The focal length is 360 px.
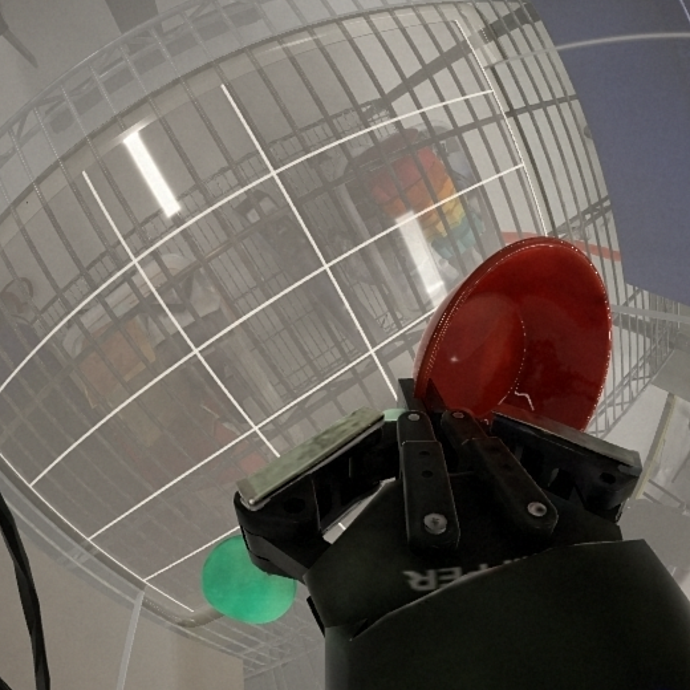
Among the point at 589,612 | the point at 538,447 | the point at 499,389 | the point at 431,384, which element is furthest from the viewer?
the point at 499,389

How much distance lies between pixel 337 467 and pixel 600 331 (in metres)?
0.20

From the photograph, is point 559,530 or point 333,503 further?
point 333,503

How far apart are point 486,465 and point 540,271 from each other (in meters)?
0.15

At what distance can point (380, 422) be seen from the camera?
0.12 m

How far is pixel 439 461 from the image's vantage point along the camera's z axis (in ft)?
0.30

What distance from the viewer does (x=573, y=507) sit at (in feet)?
0.25

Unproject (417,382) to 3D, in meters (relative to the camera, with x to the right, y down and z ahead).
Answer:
(0.030, 0.015, 0.144)

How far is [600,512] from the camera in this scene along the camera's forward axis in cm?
7.8

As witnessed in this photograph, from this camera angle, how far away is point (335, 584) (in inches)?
2.42

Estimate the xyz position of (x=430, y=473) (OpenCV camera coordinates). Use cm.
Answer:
(2.2, 3.3, 8.7)

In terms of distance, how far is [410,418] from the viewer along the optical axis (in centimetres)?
12.4

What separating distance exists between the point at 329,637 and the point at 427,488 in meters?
0.04

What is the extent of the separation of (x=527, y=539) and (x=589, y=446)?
0.152 feet

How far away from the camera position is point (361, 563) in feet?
0.22

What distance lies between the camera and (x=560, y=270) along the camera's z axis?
179 mm

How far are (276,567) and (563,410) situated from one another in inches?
8.62

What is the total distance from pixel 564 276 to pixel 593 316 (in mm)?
37

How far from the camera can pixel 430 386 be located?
0.16 m

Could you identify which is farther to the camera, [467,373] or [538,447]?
[467,373]

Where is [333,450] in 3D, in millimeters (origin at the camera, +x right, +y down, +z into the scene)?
(-3, 30, 99)

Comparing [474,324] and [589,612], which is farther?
[474,324]

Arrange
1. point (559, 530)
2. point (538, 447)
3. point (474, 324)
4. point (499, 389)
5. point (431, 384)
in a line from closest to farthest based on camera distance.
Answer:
1. point (559, 530)
2. point (538, 447)
3. point (431, 384)
4. point (474, 324)
5. point (499, 389)
